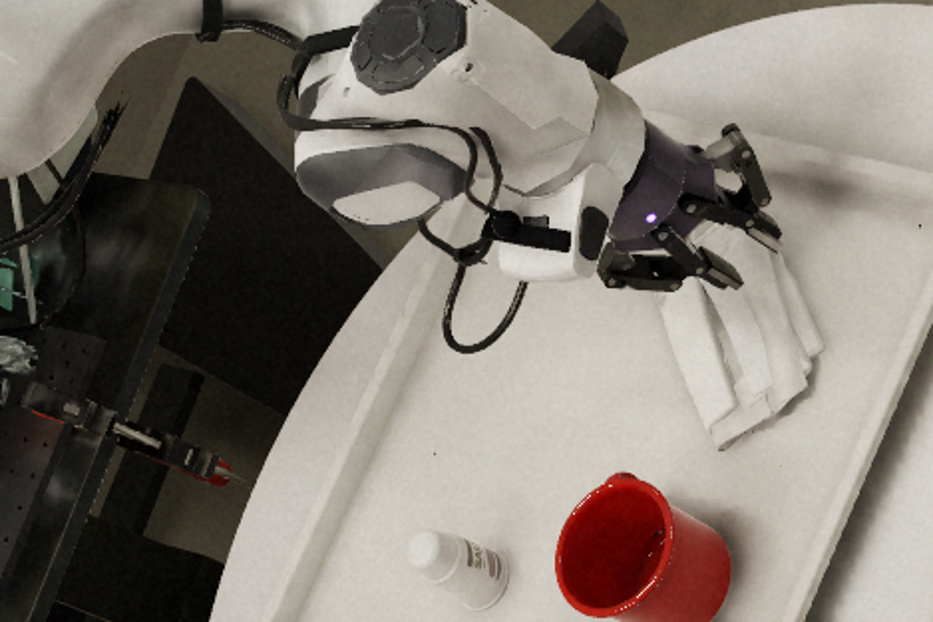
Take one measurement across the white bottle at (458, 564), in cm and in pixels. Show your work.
True size ≈ 3.9 cm
Edge pixels: (445, 592), (470, 540)
Apparent size = sqrt((470 - 445)^2 + (592 - 540)^2) = 58 px
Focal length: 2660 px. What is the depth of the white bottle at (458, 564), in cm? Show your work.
Distance from the camera = focal length * true size / apparent size = 2660 * 3.9 / 58 = 178.9 cm
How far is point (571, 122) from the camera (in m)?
1.562
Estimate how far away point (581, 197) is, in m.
1.578
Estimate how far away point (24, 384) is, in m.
2.046
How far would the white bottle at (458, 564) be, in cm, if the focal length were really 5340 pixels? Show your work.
Distance from the camera = focal length * true size / apparent size = 5340 * 3.9 / 58 = 359.1 cm
